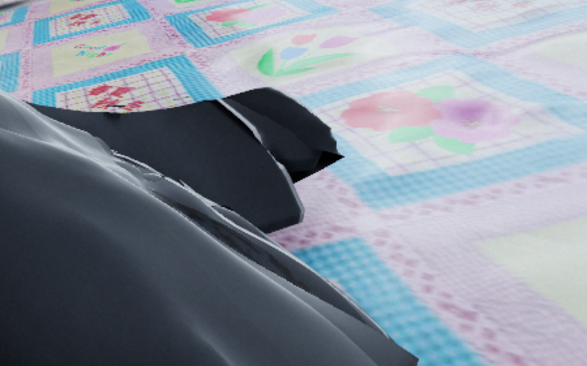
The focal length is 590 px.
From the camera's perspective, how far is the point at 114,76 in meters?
0.750

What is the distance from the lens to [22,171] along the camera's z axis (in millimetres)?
145

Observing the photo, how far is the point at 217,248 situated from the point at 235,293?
2.5cm

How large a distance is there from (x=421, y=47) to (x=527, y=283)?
403 millimetres

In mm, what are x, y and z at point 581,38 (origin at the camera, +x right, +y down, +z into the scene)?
(269, -145, 626)

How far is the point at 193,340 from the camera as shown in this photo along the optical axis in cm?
12.3

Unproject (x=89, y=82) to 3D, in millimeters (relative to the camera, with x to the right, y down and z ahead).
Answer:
(-273, -133, 743)

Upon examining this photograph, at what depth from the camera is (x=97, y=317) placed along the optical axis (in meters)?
0.118

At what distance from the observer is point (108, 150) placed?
11.51 inches

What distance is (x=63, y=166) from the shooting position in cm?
16.0

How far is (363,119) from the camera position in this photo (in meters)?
0.543

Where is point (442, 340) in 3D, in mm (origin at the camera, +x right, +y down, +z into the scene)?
(67, 73, 316)

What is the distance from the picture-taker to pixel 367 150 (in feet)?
1.606

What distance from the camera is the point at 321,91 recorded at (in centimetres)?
60.8
